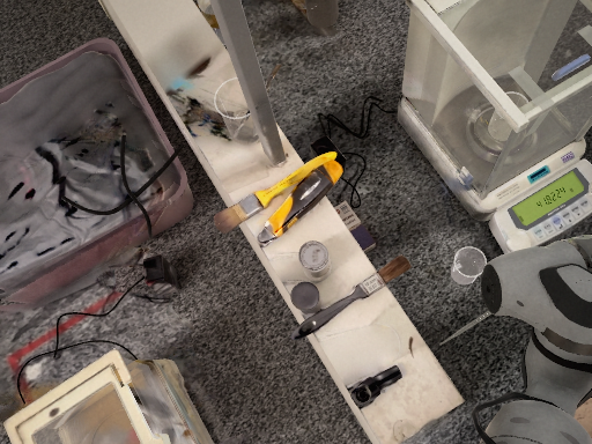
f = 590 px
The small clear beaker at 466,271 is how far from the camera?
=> 101.4 cm.
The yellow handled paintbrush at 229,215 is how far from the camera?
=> 85.1 cm.
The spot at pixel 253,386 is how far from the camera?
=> 100.5 cm.
